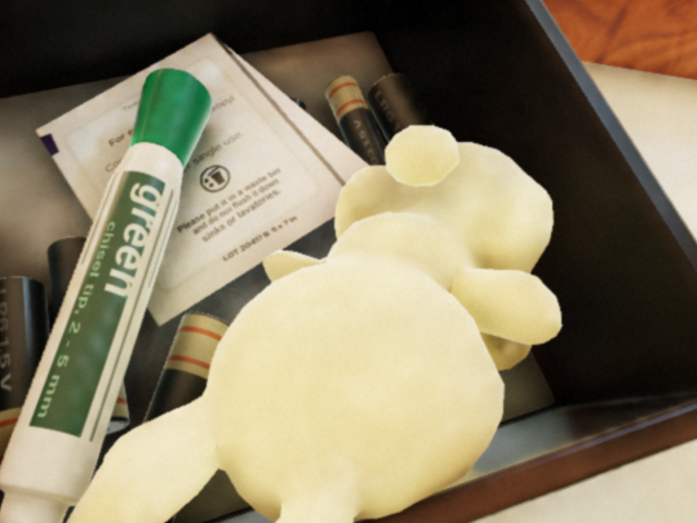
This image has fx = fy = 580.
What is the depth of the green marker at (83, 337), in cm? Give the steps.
True size ≈ 1.7 cm
Edge pixels: (52, 325), (130, 355)
Size in the image = √((130 − 52)² + (355 − 325)²) = 84 px
Depth = focal length × true size ÷ size in the image = 580 × 1.7 ÷ 84 = 11.7 cm
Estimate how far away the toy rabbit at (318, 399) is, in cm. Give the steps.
True size ≈ 4.8 cm
Edge pixels: (227, 330), (437, 491)
Size in the image = √((437 − 227)² + (491 − 330)²) = 265 px
Depth = focal length × true size ÷ size in the image = 580 × 4.8 ÷ 265 = 10.5 cm
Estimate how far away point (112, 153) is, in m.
0.164
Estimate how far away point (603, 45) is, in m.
0.200
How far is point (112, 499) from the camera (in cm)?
10.0
